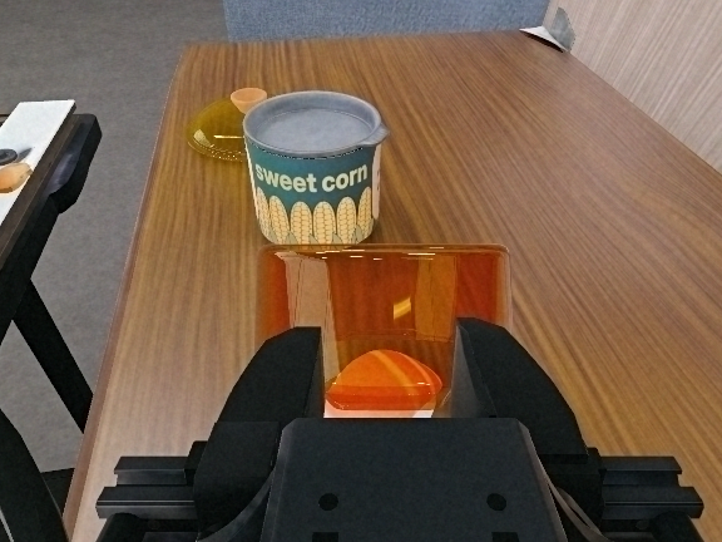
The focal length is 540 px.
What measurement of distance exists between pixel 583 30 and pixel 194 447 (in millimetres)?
487

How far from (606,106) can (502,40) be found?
151mm

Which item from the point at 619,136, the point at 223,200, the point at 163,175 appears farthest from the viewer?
the point at 619,136

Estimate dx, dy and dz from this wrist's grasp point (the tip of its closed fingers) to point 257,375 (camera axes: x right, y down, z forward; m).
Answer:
(-0.027, -0.001, -0.024)

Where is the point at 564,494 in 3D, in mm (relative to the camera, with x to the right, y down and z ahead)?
(29, 32, 77)

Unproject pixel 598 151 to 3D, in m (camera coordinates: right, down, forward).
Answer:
(0.155, -0.078, 0.351)

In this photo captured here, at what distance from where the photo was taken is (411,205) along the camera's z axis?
0.997 feet

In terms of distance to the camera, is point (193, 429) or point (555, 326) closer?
point (193, 429)

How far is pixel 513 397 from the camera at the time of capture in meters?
0.097

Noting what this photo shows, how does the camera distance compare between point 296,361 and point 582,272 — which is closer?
point 296,361

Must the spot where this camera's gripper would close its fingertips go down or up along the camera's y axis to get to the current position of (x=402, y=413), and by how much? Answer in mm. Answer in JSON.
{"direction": "down", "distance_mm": 24}

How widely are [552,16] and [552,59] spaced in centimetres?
6.9

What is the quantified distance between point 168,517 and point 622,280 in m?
0.231

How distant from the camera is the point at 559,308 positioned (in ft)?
0.796

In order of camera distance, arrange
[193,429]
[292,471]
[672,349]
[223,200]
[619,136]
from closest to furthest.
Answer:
[292,471]
[193,429]
[672,349]
[223,200]
[619,136]

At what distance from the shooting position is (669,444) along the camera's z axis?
0.191 meters

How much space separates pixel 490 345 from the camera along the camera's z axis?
114 mm

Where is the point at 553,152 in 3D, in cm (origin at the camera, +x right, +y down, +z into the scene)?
(12.5, -7.7, 34.9)

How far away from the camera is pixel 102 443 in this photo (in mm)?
193

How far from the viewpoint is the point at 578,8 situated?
1.528 feet

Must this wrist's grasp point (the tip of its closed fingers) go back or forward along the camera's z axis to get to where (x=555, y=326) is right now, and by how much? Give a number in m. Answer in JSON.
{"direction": "forward", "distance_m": 0.100}

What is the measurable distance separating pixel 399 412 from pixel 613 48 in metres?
0.382

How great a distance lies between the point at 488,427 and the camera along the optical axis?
0.061 m

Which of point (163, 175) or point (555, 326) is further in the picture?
point (163, 175)

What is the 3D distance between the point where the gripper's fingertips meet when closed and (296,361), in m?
0.028

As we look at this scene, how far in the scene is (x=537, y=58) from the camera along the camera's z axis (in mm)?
476

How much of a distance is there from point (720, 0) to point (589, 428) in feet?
0.922
